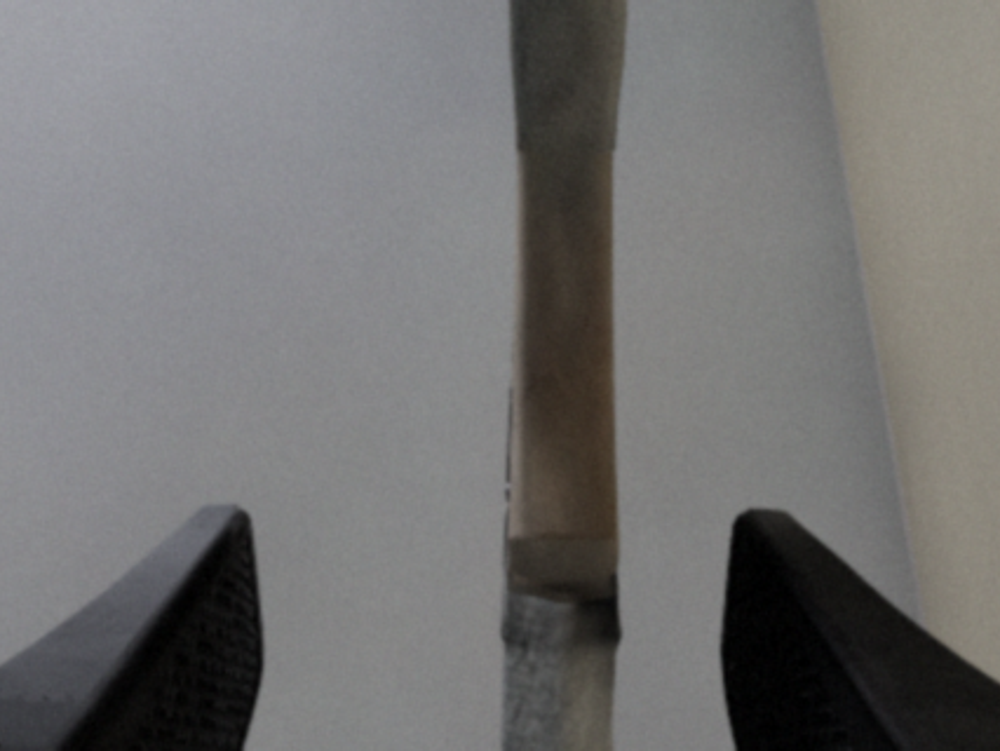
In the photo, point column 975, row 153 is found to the right of the gripper.
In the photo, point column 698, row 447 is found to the right of the gripper.
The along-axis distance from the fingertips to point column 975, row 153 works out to 35 centimetres.
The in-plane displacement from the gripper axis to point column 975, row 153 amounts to 20 centimetres right and 3 centimetres down.
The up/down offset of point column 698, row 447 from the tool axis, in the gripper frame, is 19 centimetres down.
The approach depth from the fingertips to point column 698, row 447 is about 39 centimetres.
